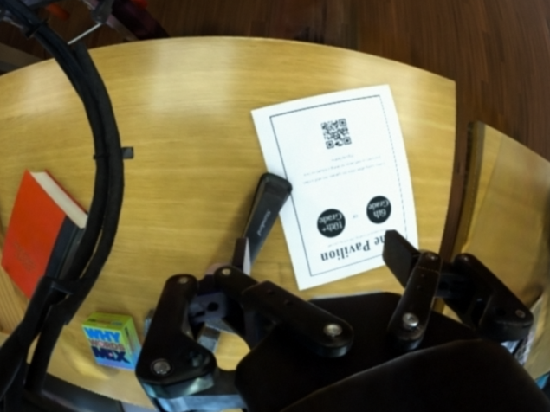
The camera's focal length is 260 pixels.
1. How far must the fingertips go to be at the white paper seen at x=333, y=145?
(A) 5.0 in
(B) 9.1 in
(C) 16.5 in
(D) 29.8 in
B
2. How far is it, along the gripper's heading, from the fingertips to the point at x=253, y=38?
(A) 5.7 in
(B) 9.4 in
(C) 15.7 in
B
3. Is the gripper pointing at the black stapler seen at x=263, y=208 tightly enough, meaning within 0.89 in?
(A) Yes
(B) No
B
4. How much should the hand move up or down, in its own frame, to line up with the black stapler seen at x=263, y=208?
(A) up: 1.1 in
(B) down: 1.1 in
B
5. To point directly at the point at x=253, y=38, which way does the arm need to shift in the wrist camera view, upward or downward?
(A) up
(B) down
A
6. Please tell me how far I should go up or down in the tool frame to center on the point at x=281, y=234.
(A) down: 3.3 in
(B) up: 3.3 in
A
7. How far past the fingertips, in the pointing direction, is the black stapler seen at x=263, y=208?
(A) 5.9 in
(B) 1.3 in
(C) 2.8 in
A
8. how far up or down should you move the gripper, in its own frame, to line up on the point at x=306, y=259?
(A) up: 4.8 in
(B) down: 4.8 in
B
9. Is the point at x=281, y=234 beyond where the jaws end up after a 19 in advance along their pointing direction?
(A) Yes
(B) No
B
